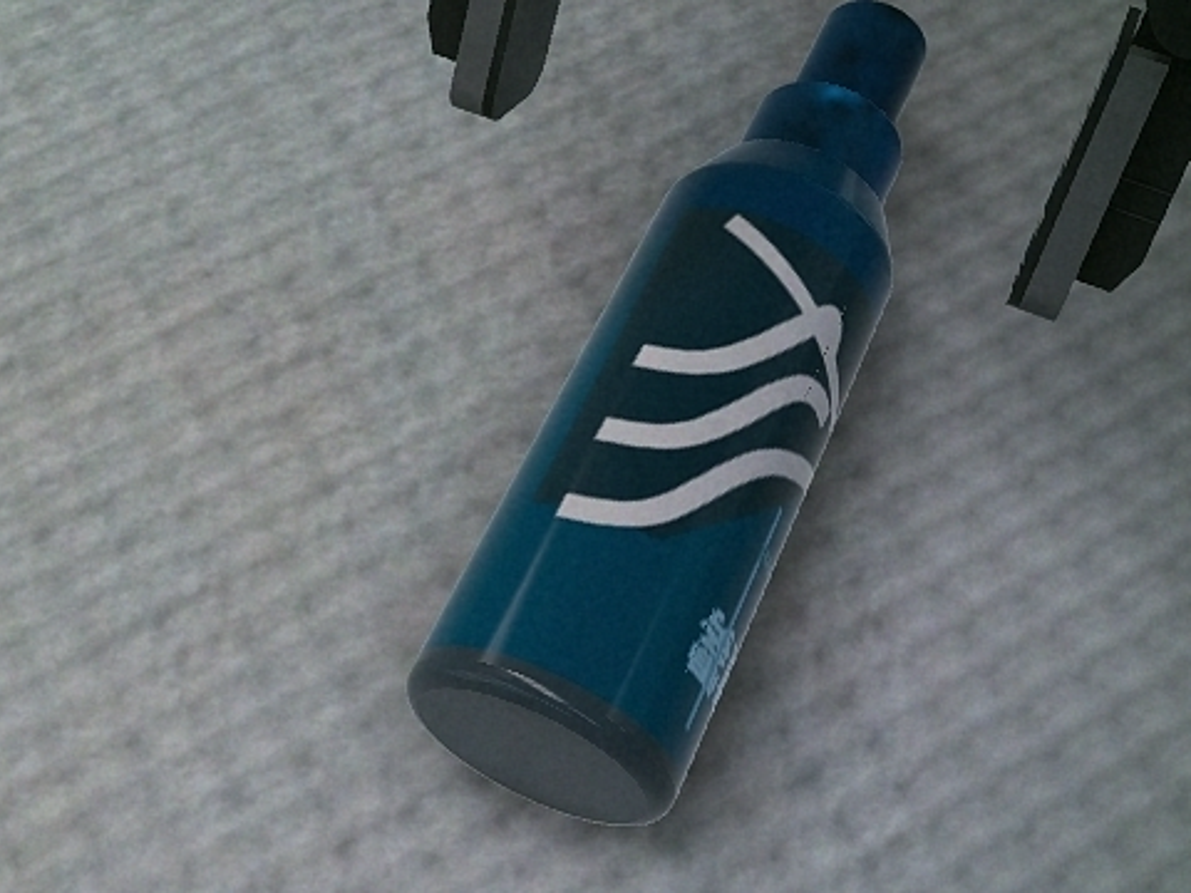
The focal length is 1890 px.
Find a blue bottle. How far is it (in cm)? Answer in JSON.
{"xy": [661, 544], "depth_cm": 26.5}
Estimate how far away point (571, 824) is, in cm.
28.8
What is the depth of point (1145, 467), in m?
0.315
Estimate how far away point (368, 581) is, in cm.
30.9
